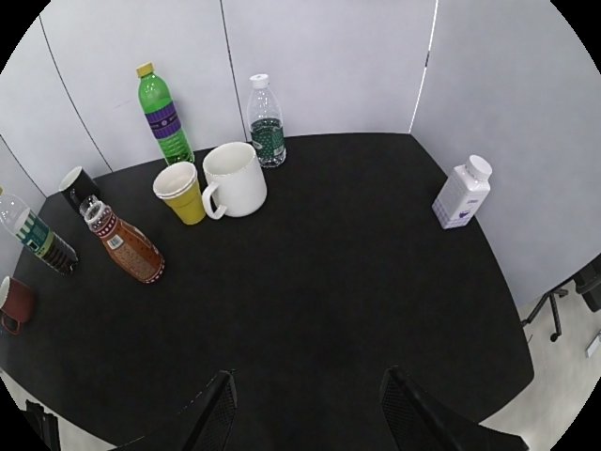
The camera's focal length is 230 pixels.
Between the brown coffee bottle near x=118, y=243 and the white cup near x=234, y=184, the more distant from the lens is the white cup.
Of the surface at x=371, y=61 and the white container near x=461, y=192, the shallower in depth is the white container near x=461, y=192.
The cola bottle near x=47, y=252 lies at roughly 240 mm from the camera.
Between the brown coffee bottle near x=118, y=243 and the clear water bottle near x=259, y=113, the distance is 283 mm.
The photo places the surface at x=156, y=200 at a depth of 405 mm.
Judging by eye, the surface at x=143, y=55 is 286 mm from the camera.
From the lens, the green soda bottle near x=167, y=123 is about 352 mm away.
Along the camera's viewing axis, the yellow cup near x=185, y=177 is 348 mm out.
